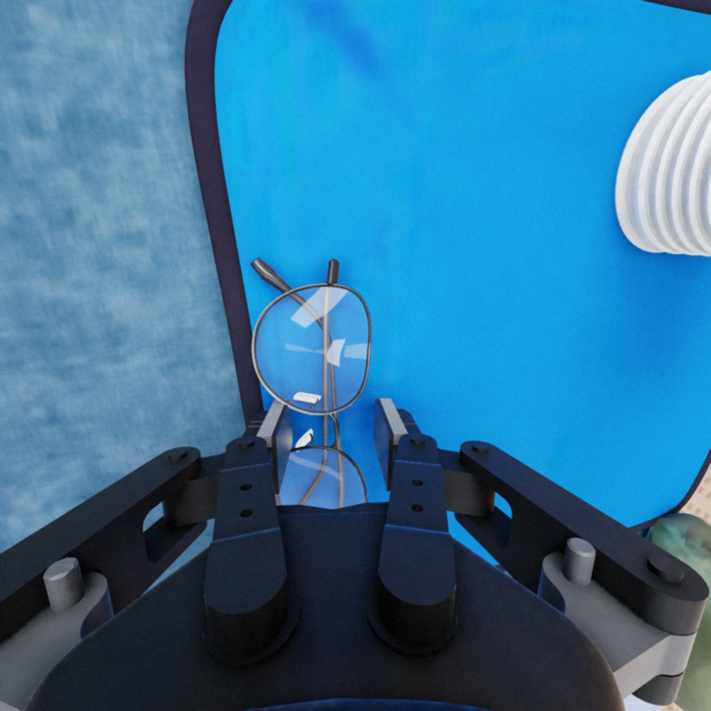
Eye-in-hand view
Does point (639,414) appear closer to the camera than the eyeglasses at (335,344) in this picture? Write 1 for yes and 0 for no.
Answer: 0
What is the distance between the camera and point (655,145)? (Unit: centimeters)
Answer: 14.4 centimeters
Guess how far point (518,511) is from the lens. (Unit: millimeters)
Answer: 87 millimeters
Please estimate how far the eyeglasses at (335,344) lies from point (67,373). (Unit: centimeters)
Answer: 10.2 centimeters
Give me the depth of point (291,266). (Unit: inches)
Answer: 5.4 inches
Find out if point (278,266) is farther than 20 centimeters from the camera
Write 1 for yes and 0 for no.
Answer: 0
